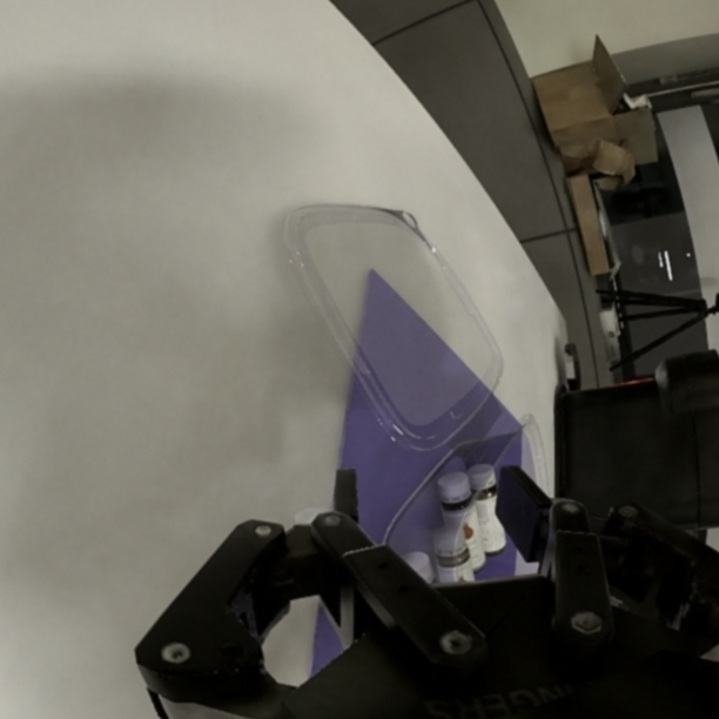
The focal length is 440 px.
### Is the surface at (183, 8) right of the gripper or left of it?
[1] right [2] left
2

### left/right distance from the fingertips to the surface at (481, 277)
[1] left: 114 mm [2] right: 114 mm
2

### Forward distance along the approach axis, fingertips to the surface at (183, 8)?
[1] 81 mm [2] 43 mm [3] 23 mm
2

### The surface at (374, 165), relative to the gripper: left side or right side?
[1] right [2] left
2

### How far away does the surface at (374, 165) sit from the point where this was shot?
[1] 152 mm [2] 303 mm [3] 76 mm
2

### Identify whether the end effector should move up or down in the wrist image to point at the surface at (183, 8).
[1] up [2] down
1

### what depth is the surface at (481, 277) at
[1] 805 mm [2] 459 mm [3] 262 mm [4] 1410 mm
2

